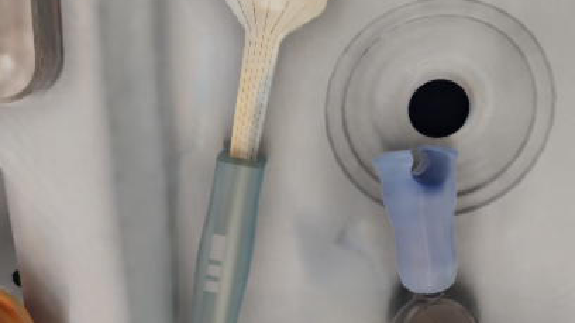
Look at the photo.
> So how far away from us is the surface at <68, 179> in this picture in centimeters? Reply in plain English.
The z-distance from the camera to the surface at <68, 179> is 19 centimetres.
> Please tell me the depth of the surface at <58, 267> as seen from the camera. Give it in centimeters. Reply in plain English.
The distance from the camera to the surface at <58, 267> comes out to 19 centimetres.
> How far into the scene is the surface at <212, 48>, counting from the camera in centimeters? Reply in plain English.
The camera is separated from the surface at <212, 48> by 24 centimetres.
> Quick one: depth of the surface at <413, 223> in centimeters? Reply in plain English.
The surface at <413, 223> sits 22 centimetres from the camera.
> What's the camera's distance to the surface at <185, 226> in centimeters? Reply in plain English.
The surface at <185, 226> sits 25 centimetres from the camera.
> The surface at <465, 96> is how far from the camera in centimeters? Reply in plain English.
The estimated depth of the surface at <465, 96> from the camera is 25 centimetres.
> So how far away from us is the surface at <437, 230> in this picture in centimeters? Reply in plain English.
From the lens, the surface at <437, 230> is about 22 centimetres away.
